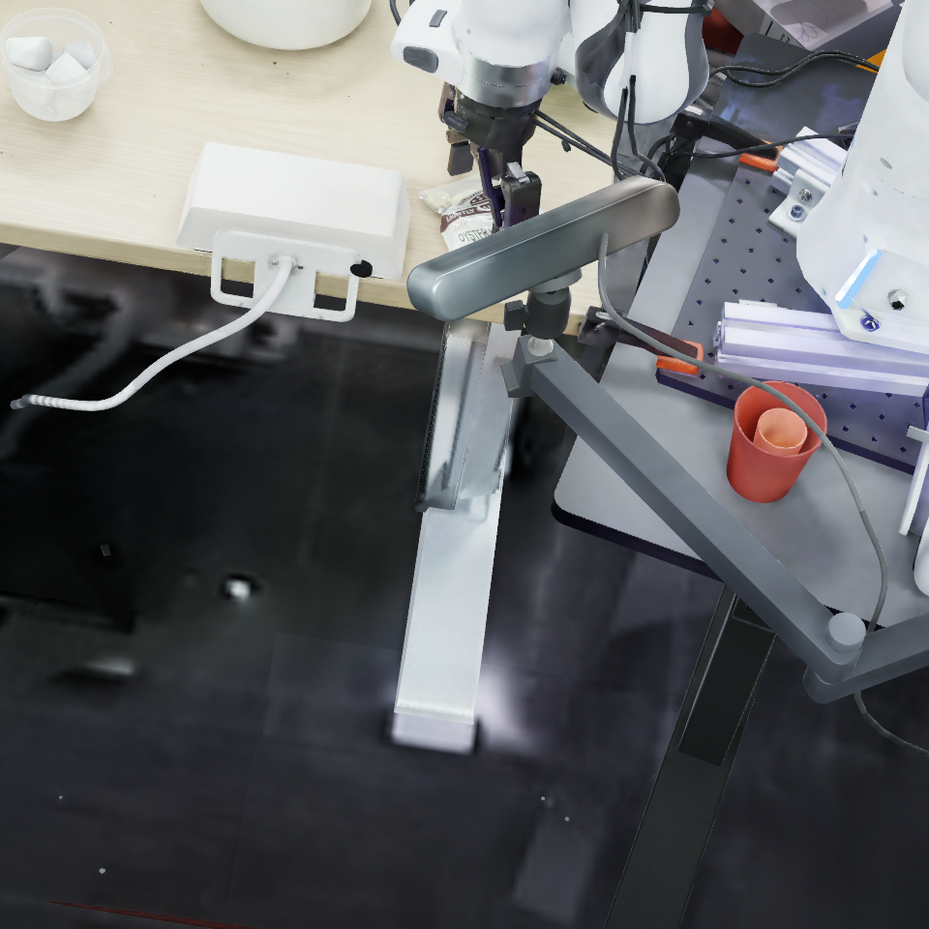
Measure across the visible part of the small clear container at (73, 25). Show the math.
Actual size ~ 9.6 cm
Opposite edges: (29, 10), (82, 112)
Apparent size = sqrt((82 - 29)**2 + (112 - 10)**2) = 115 px
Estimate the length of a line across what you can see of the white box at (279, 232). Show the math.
Actual size ~ 18.6 cm
Opposite edges: (181, 217), (405, 252)
Apparent size = sqrt((405 - 181)**2 + (252 - 217)**2) = 227 px
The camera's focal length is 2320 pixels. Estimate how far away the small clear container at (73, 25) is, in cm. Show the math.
Distance = focal length * actual size / apparent size = 2320 * 9.6 / 115 = 193.7 cm
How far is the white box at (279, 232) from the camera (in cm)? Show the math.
Distance = focal length * actual size / apparent size = 2320 * 18.6 / 227 = 190.1 cm
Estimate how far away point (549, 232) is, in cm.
135.3
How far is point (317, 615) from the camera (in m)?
2.61
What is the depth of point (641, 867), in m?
2.39
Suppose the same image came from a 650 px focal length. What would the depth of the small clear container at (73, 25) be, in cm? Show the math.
Distance = focal length * actual size / apparent size = 650 * 9.6 / 115 = 54.3 cm
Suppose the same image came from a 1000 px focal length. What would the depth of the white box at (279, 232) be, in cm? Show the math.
Distance = focal length * actual size / apparent size = 1000 * 18.6 / 227 = 81.9 cm
